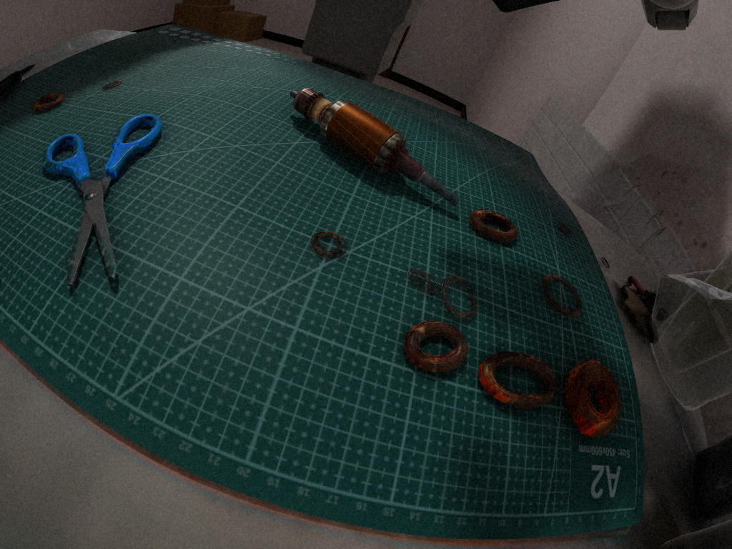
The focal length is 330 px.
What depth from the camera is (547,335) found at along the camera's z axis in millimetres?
164

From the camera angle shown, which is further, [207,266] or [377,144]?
[377,144]

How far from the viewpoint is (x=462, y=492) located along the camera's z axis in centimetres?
10.4

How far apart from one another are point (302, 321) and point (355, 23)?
23.75 inches

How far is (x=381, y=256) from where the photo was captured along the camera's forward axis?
16.5 cm

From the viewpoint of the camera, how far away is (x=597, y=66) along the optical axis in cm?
76.6

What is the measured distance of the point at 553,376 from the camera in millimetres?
142

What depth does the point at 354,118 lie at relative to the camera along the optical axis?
20.0cm

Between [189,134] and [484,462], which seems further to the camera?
[189,134]

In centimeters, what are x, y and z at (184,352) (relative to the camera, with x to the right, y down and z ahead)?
(-6.5, 2.8, 10.2)

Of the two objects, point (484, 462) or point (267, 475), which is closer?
point (267, 475)

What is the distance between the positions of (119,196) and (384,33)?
0.56 metres

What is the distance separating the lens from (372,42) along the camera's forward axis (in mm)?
505

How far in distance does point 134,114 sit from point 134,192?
10.1cm

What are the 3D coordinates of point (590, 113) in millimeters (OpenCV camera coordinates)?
(705, -507, 770)

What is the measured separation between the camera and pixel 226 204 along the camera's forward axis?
15.1 cm

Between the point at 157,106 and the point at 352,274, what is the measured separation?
0.665 feet

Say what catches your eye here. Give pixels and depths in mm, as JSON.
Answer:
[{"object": "clear plastic bag", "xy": [684, 317], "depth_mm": 185}, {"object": "large copper coil", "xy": [609, 393], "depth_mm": 136}, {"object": "copper wound motor rotor", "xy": [356, 131], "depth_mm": 200}, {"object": "blue scissors", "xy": [126, 150], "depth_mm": 142}, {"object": "small clutter", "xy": [635, 313], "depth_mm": 246}, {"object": "thick copper coil", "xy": [505, 223], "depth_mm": 213}]
